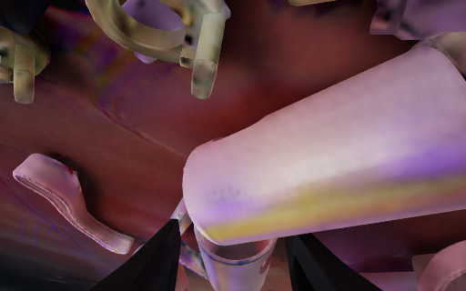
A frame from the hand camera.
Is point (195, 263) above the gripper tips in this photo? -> No
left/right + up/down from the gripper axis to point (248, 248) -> Right by 0.9 centimeters and down by 3.4 centimeters
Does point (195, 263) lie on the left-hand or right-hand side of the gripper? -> Left
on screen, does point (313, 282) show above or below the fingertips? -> Below
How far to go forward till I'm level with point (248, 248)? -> 1.9 centimeters
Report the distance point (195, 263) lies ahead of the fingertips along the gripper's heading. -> 1.1 centimeters
